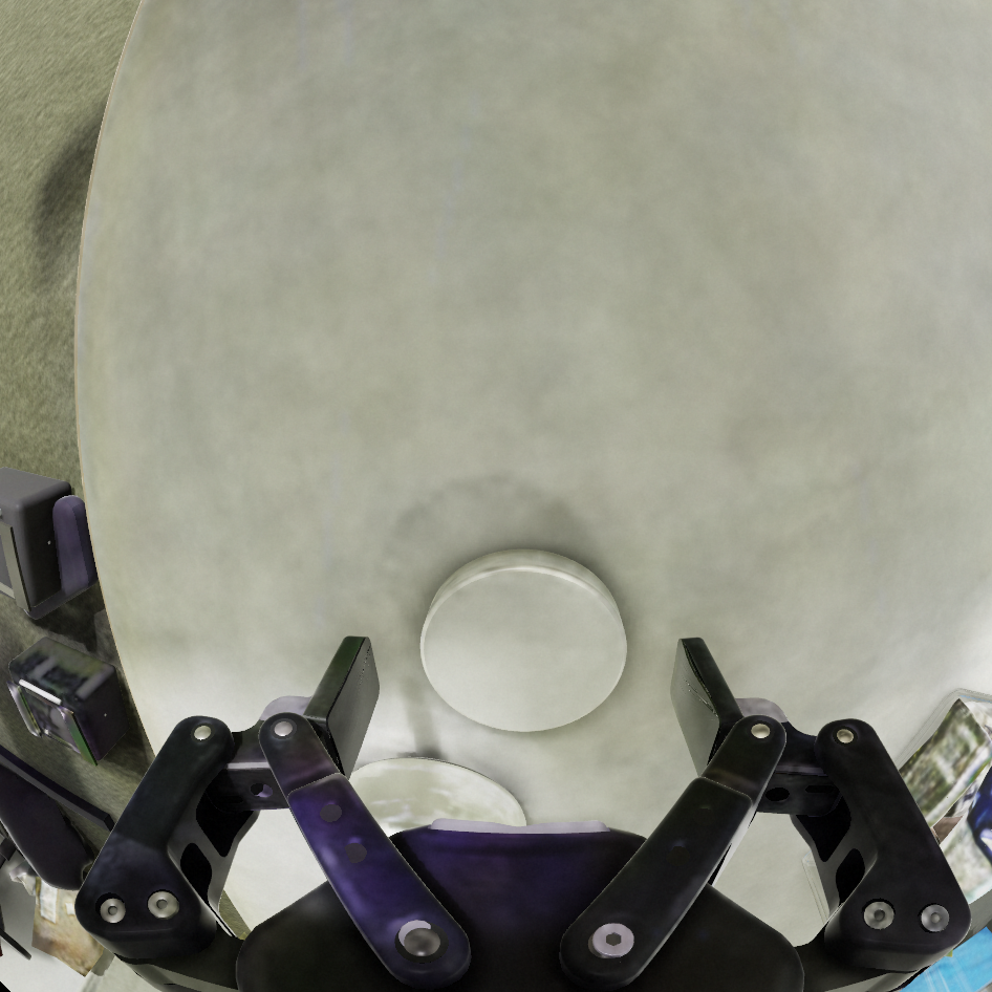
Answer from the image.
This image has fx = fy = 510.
Where's point [380, 332] relative to the claw, left or right?
=> left
how far is point [634, 436] away from the gripper tips
No need to be exact.
=> ~0.07 m
How far into the scene is point [380, 332], counting from the camera? No need to be exact.
=> ~0.14 m
Based on the hand-eye camera, up or down to aim at point [380, 332]?
=> up
